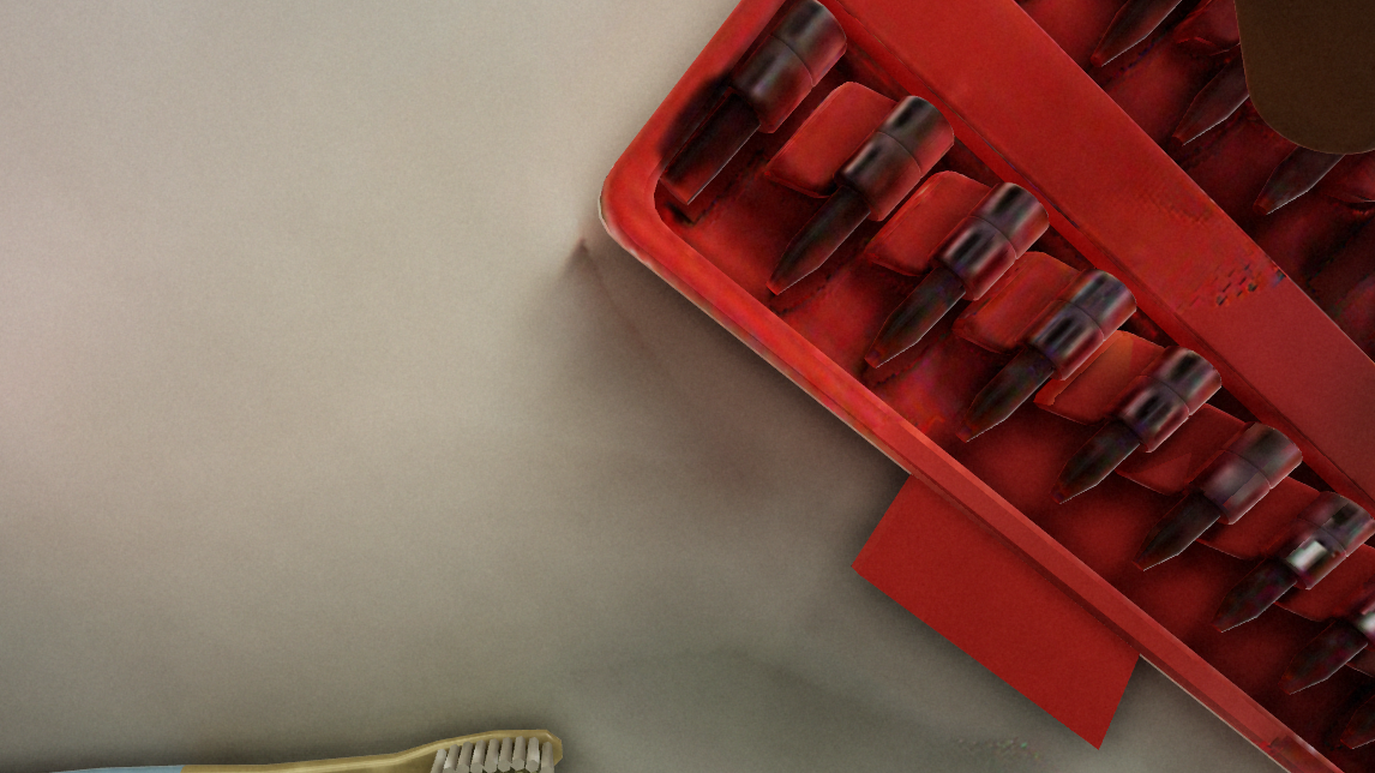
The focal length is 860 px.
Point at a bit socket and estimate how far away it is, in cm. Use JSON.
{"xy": [806, 29], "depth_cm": 13.9}
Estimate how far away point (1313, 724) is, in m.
0.20
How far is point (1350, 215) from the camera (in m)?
0.17
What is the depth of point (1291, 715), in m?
0.20
